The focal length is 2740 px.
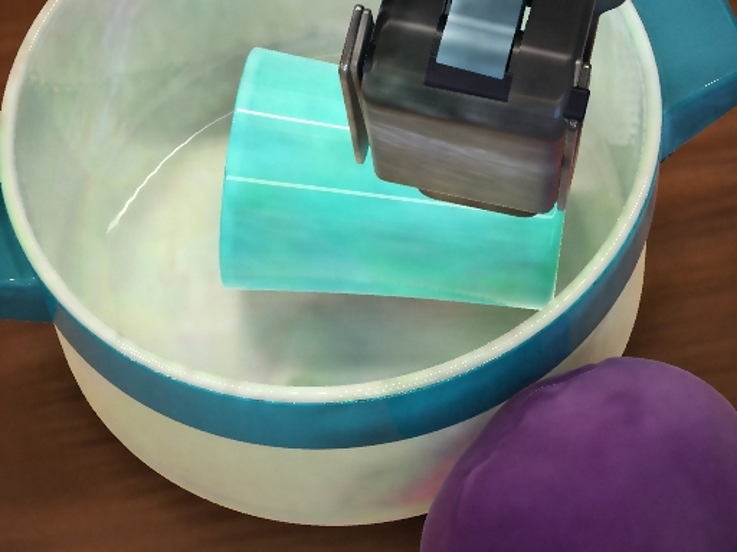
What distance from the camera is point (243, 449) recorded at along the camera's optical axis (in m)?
0.499

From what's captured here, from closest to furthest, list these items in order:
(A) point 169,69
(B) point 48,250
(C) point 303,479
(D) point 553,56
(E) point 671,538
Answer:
(D) point 553,56, (E) point 671,538, (C) point 303,479, (B) point 48,250, (A) point 169,69

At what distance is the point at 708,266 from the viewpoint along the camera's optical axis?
1.831 feet

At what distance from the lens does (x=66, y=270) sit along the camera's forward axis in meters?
0.554

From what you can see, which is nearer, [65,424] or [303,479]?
[303,479]

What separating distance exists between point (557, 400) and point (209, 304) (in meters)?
0.102

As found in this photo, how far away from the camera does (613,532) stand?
466 mm

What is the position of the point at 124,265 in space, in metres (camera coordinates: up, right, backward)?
(0.002, -0.050, -0.562)

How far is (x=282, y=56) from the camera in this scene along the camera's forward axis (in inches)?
21.10

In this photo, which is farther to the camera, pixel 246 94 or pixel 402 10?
pixel 246 94

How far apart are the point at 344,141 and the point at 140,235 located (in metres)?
0.064

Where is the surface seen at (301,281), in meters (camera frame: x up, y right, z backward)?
(-0.001, -0.013, -0.533)

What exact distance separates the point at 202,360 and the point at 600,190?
89mm

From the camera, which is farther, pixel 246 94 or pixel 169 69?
pixel 169 69

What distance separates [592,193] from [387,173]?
0.168m

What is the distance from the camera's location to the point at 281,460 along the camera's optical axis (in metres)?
0.500

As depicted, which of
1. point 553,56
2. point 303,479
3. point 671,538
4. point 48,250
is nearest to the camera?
point 553,56

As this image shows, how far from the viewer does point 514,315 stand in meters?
0.550

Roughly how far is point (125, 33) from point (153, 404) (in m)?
0.093

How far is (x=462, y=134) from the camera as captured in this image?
14.33 inches

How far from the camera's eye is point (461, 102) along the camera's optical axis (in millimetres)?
355

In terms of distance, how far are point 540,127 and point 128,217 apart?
226 millimetres

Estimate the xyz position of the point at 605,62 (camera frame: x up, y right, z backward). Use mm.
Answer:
(42, 47, -539)
